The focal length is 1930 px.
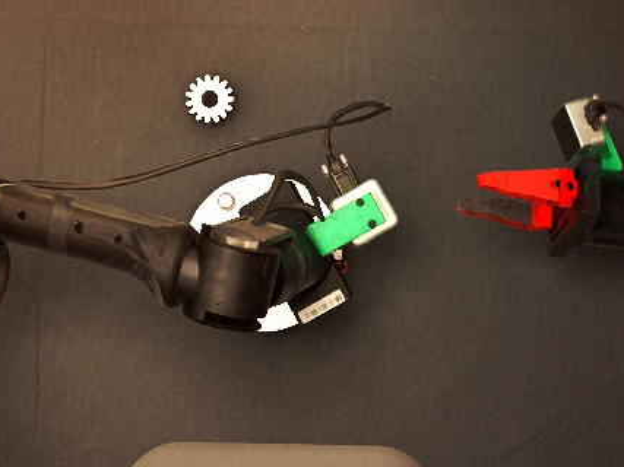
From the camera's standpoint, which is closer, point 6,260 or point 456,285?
point 6,260

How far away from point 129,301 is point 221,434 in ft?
0.464

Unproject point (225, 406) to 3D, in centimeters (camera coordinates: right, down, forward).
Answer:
(-7.5, 15.1, 168.2)

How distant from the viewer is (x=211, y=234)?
4.552 feet

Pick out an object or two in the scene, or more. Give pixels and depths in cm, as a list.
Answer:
- metal gear (196,94): 167.0 cm

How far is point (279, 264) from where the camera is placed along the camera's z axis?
142.8 centimetres

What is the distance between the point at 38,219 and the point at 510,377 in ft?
1.585

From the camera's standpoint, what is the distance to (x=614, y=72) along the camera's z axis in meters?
1.692

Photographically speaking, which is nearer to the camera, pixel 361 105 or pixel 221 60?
pixel 361 105

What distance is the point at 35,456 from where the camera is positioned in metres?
1.681

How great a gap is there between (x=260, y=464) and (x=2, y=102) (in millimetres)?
707

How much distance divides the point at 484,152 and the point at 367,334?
190 millimetres

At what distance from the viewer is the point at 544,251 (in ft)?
5.528

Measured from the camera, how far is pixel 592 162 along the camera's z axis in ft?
4.895

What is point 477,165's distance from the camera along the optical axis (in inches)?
66.51

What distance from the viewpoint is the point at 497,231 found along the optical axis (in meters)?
1.686

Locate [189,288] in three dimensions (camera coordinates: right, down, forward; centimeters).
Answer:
(-8.8, 3.9, 138.7)
